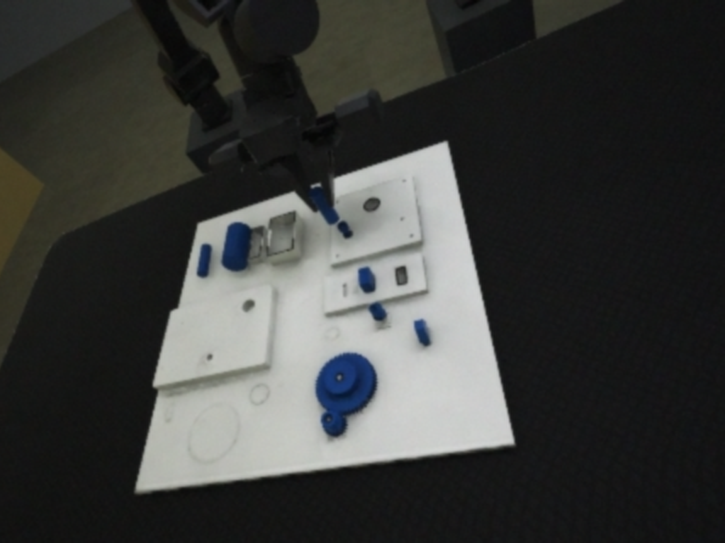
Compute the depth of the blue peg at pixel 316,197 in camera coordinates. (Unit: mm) about 519 millimetres
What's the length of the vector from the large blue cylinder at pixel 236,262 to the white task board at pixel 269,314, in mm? about 106 millimetres
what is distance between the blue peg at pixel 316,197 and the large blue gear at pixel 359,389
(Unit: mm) about 207 millimetres
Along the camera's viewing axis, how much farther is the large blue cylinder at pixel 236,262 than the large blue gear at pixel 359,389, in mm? about 157 millimetres
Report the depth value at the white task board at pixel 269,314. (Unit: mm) about 547 millimetres
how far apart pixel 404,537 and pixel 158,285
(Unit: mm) about 483 millimetres
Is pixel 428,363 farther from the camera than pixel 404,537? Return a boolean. true
